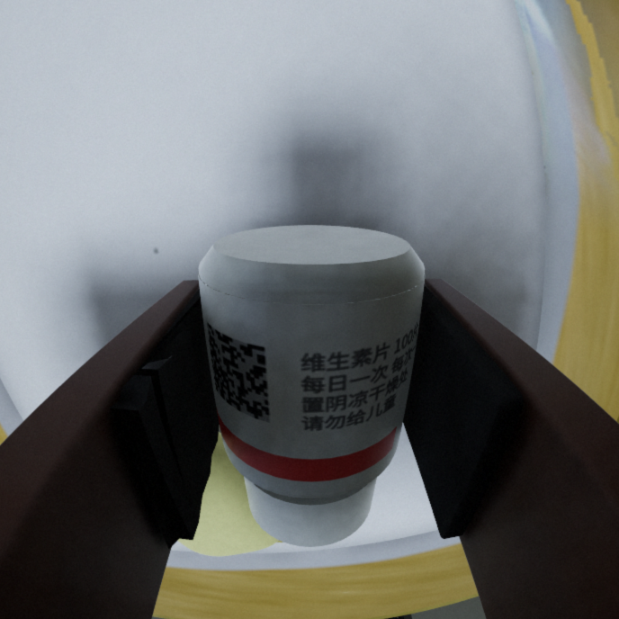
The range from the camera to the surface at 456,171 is 7.9 centimeters.
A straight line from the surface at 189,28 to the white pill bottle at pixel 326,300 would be 8.1 centimeters long.
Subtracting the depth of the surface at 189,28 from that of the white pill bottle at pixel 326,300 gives -2.4 centimeters.
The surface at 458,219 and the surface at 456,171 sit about 1.3 centimeters from each other.
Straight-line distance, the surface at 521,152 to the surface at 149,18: 10.6 centimeters.
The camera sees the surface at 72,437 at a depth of 2.3 centimeters.
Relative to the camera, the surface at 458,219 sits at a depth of 8.3 centimeters.
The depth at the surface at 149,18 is 6.2 centimeters.
